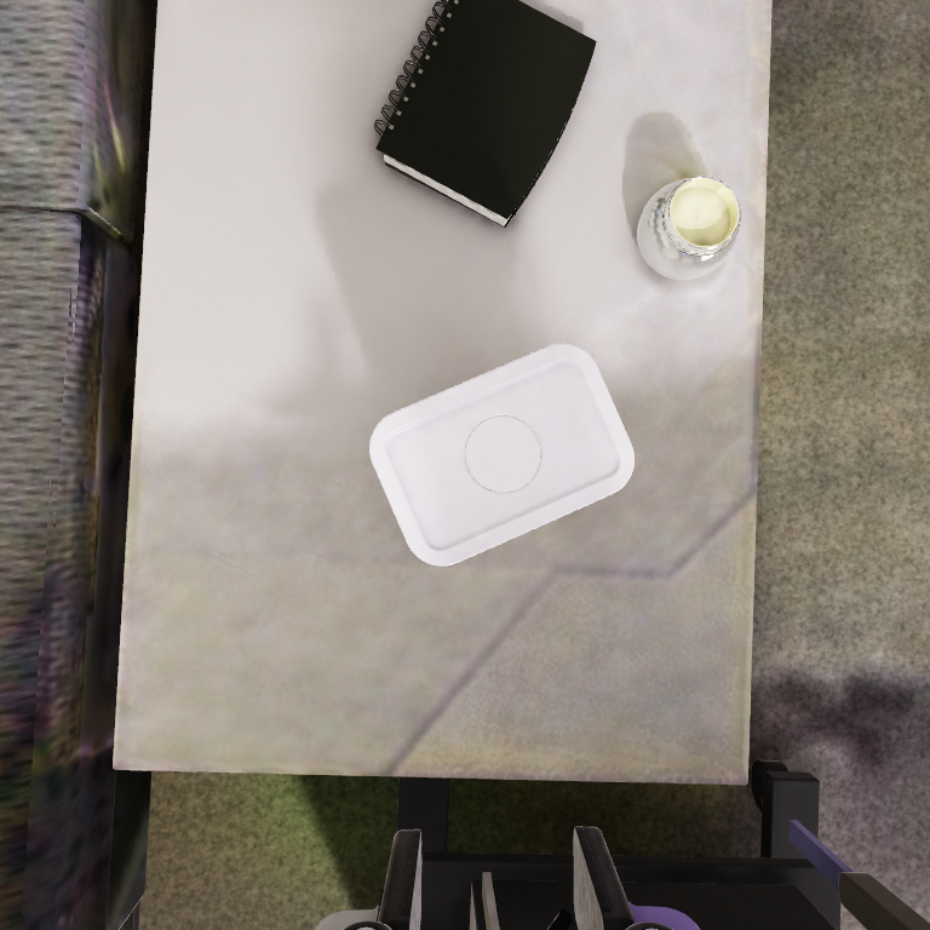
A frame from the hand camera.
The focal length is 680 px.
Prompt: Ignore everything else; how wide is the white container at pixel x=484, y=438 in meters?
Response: approx. 0.104 m

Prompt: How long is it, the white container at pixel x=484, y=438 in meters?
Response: approx. 0.158 m

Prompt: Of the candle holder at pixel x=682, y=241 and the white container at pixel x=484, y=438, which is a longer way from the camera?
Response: the candle holder

